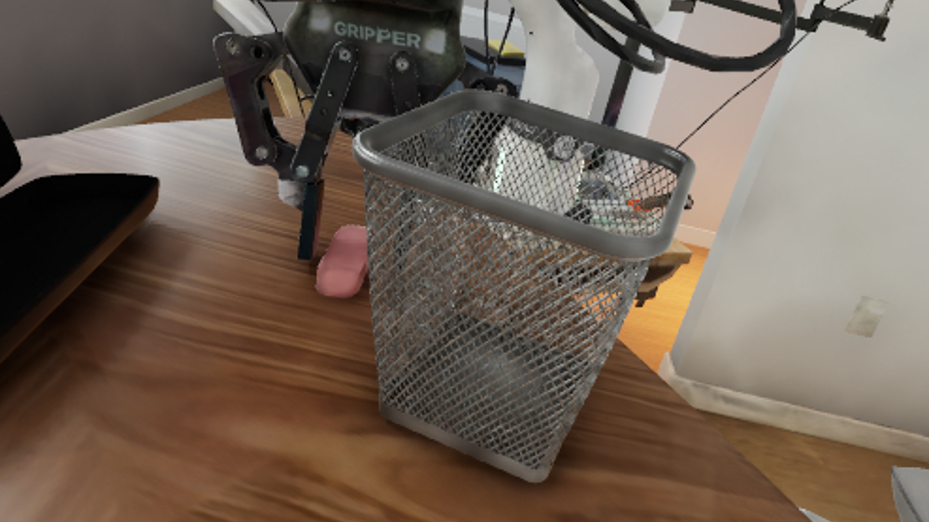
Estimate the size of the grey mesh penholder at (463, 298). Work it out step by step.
Physical size ≈ 13.5 cm
Opposite edges: (407, 427), (549, 107)
Size in the image = √((549 − 407)² + (427 − 107)²) = 350 px
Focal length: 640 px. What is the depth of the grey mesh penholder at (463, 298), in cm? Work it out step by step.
Distance = focal length × physical size ÷ size in the image = 640 × 13.5 ÷ 350 = 24.7 cm
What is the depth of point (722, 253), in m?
1.812
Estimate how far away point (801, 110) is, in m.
1.636
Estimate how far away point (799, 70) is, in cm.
159.8
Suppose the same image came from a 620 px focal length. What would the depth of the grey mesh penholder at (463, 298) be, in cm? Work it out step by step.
Distance = focal length × physical size ÷ size in the image = 620 × 13.5 ÷ 350 = 23.9 cm
